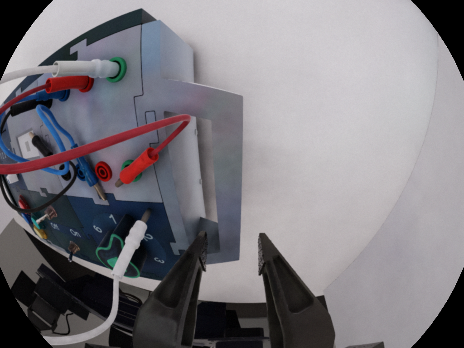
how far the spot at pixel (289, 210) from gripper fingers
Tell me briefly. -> The fingertips are 0.117 m from the spot at pixel (289, 210).
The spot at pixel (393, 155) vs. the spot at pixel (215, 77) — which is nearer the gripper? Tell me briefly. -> The spot at pixel (215, 77) is the nearer one.
